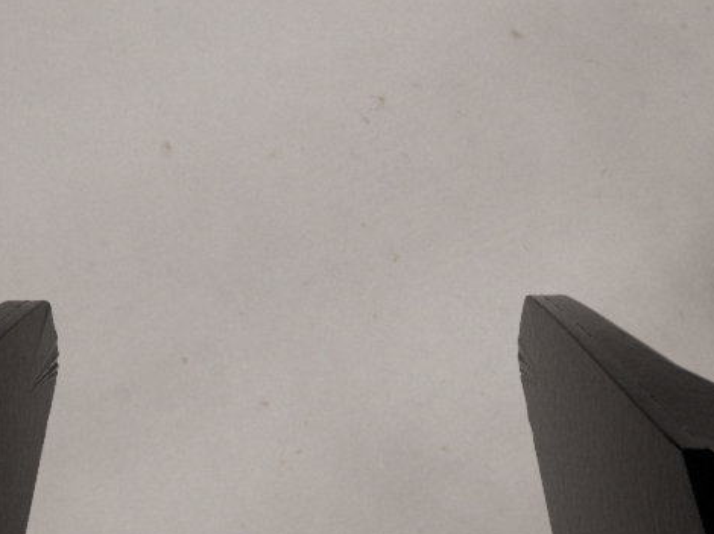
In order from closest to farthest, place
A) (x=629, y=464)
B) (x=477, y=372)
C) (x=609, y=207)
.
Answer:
(x=629, y=464) → (x=477, y=372) → (x=609, y=207)

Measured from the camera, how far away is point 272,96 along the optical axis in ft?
1.237

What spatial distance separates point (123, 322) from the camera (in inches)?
13.35

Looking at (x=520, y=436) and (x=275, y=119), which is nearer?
(x=520, y=436)

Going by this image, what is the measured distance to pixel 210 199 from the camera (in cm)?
35.9

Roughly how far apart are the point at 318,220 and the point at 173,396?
0.076 m

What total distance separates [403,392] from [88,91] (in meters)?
0.145

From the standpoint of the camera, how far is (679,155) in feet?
1.297

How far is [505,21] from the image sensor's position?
404mm

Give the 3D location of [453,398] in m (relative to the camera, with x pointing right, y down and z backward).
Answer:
(0.030, 0.042, -0.348)

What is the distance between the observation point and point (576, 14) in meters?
0.411

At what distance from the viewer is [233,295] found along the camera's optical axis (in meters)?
0.348

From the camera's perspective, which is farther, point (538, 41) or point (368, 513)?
point (538, 41)

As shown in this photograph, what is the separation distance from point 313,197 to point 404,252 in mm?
35

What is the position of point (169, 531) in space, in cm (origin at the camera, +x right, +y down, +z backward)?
(-5.5, 7.7, -31.9)

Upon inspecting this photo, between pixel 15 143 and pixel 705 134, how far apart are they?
0.242m

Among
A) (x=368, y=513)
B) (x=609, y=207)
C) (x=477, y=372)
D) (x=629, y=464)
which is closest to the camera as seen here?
(x=629, y=464)

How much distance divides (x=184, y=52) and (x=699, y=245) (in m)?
0.190

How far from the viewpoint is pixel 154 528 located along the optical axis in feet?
1.044

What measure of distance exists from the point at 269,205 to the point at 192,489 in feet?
0.315

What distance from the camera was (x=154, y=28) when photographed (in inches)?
14.93

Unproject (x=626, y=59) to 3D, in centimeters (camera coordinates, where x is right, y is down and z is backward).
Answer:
(9.9, -7.7, -40.7)

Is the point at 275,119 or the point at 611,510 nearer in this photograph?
the point at 611,510
